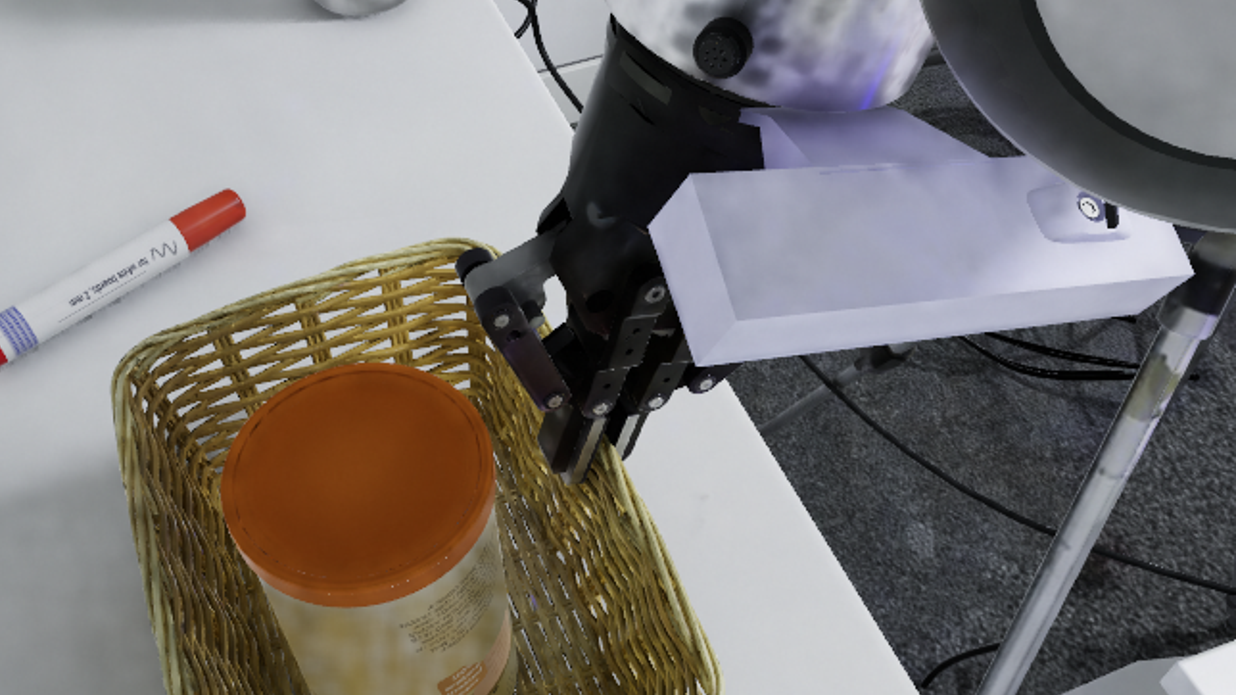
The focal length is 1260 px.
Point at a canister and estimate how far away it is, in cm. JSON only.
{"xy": [350, 517], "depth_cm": 33.9}
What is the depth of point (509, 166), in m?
0.67
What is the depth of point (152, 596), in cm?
41.3
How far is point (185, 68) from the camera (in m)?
0.73
